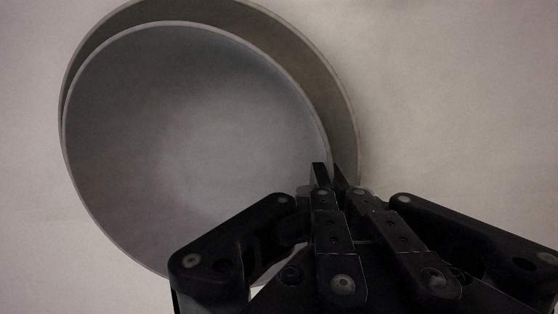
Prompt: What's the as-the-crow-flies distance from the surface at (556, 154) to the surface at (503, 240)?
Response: 16.1 centimetres.

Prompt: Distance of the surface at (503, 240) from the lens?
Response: 9.5 centimetres.

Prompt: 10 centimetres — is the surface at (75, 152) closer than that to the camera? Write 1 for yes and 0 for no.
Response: 0

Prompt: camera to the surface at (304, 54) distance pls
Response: 17.5 centimetres.

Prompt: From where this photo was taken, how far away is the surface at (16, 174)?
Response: 27.6 centimetres.

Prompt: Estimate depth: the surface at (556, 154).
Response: 19.8 centimetres.

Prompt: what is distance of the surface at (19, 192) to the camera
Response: 28.4 centimetres.

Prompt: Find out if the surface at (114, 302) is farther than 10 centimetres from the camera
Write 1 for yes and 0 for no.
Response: 1

